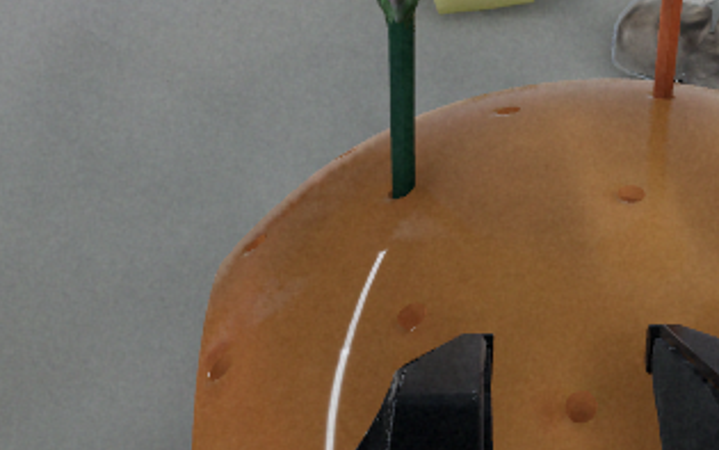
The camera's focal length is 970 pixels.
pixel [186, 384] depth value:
443mm
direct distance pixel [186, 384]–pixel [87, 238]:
122mm
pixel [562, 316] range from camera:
133mm
